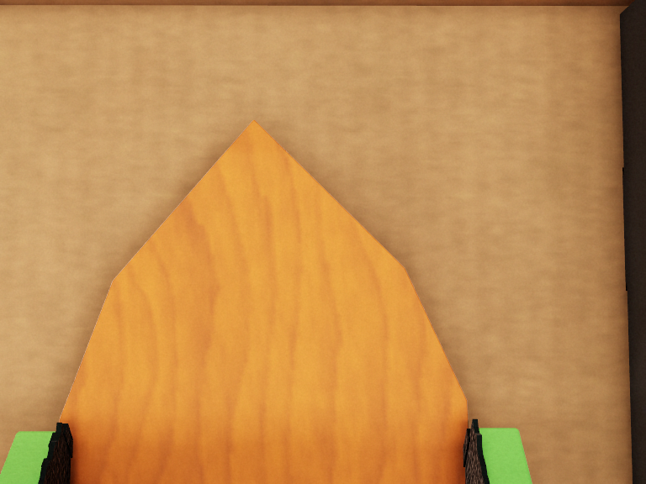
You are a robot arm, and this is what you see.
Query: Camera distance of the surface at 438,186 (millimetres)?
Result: 155
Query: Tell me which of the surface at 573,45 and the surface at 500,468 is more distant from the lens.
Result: surface at 573,45
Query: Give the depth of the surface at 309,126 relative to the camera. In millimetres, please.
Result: 156
